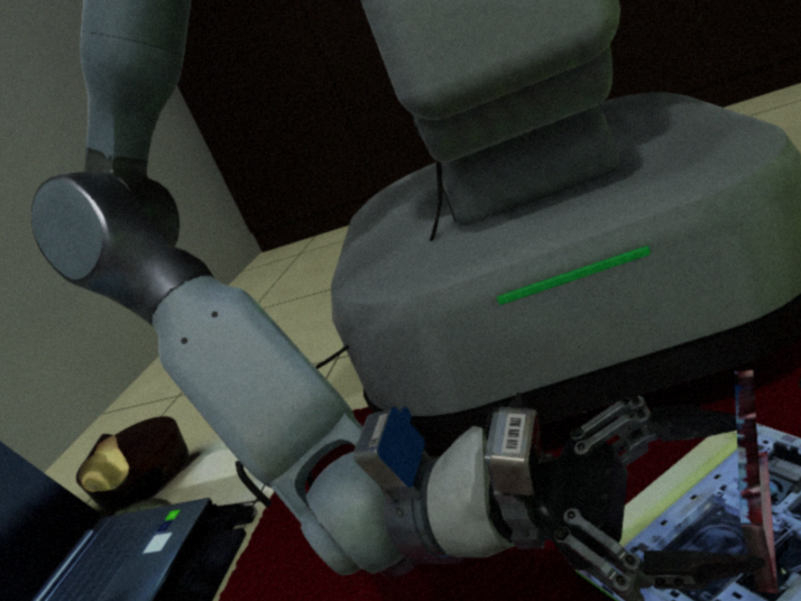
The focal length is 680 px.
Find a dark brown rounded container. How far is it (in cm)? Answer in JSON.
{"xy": [110, 470], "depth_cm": 107.3}
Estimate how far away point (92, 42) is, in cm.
58.0
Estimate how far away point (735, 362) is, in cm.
73.1
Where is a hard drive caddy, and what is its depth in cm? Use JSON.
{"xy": [753, 523], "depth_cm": 33.8}
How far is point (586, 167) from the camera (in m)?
0.765
